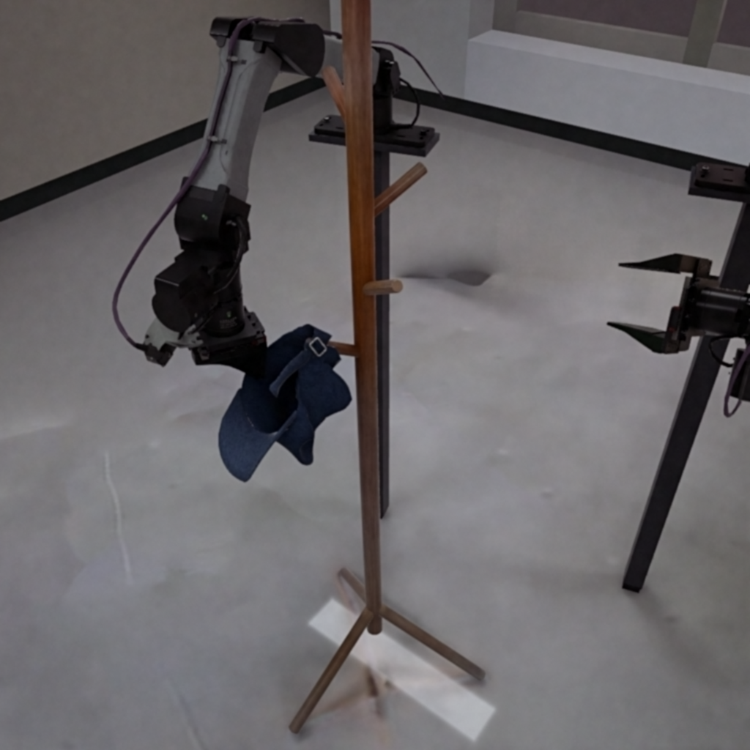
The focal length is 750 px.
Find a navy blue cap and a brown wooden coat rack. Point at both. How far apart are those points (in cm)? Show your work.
Navy blue cap: at (316, 392), depth ≈ 101.8 cm
Brown wooden coat rack: at (354, 89), depth ≈ 84.9 cm
Gap across the image ≈ 34.9 cm
Depth gap = 101.8 - 84.9 = 16.9 cm
Distance = √(gap across the image² + depth gap²) = √(34.9² + 16.9²) = 38.8 cm
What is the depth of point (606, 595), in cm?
170.4
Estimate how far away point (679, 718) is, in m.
1.483
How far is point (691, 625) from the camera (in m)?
1.641
